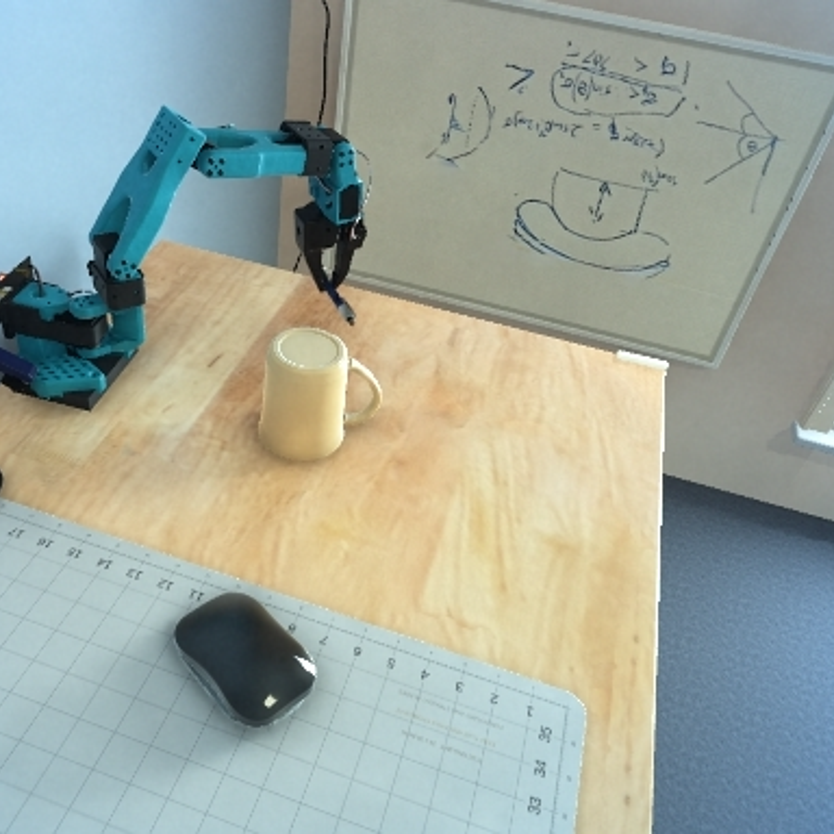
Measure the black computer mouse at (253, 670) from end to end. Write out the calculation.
Real size ≈ 10.1 cm
Edges: (195, 609), (292, 711)
Apparent size = √((292 - 195)² + (711 - 609)²) = 141 px
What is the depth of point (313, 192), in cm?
78.8
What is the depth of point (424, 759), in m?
0.523
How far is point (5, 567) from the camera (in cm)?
59.5
